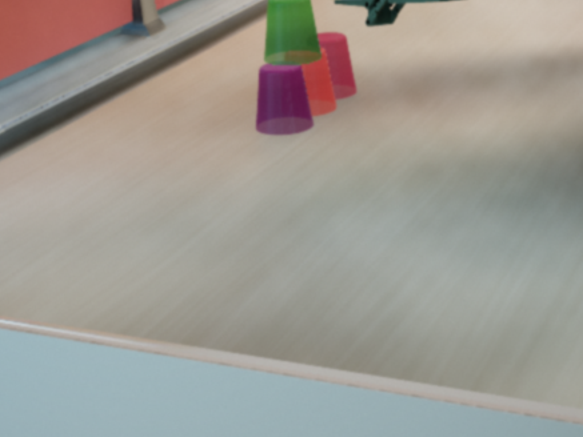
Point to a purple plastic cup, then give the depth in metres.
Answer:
(286, 88), 1.602 metres

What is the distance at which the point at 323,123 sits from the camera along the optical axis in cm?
165.6

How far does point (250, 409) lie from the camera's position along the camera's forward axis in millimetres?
936

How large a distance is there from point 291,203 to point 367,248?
0.160 meters

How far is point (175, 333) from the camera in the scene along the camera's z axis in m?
1.112

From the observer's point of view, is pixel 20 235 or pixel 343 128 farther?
pixel 343 128

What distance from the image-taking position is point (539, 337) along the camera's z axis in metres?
1.060

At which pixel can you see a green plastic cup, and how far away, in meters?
[292,39], 1.611 meters

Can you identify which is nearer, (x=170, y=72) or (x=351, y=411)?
(x=351, y=411)

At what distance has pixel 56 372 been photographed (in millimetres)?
1005

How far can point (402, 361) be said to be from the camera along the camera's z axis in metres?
1.037

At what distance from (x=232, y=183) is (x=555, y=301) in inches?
18.66

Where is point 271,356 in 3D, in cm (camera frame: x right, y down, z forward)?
(-1.7, 11.7, 106.1)

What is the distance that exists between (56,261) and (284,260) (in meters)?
0.239

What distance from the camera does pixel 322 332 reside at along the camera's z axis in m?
1.095

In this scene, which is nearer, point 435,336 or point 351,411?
point 351,411

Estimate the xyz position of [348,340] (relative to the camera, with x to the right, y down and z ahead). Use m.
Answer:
(0.049, 0.105, 1.078)

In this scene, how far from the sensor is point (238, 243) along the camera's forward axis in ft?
4.248

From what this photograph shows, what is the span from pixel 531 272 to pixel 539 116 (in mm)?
484
